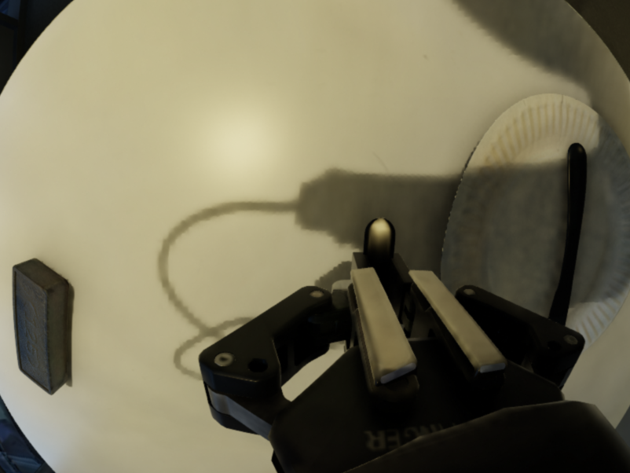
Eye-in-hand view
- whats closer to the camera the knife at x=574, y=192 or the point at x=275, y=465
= point at x=275, y=465
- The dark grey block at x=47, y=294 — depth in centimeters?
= 18
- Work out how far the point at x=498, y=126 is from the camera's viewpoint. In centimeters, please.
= 16
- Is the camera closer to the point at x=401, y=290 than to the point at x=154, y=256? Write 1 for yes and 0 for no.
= 1
